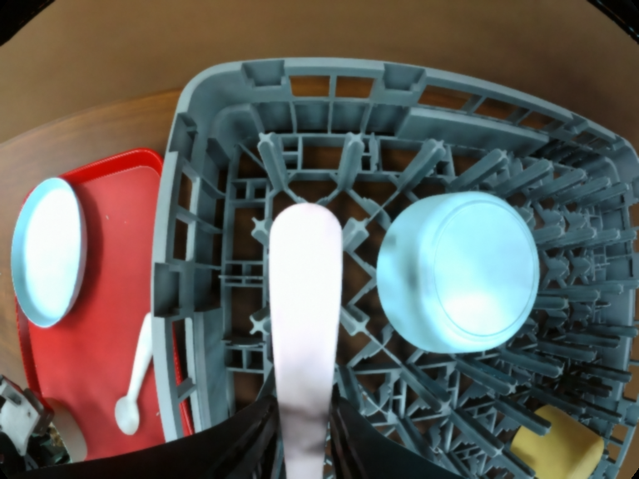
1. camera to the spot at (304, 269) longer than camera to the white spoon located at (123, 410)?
no
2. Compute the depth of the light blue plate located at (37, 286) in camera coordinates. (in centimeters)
21.5 cm
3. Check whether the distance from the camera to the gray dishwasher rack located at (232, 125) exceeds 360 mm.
no
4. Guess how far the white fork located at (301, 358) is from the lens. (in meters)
0.071 m
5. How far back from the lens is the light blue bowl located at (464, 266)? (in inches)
5.3 in
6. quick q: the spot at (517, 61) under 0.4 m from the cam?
yes
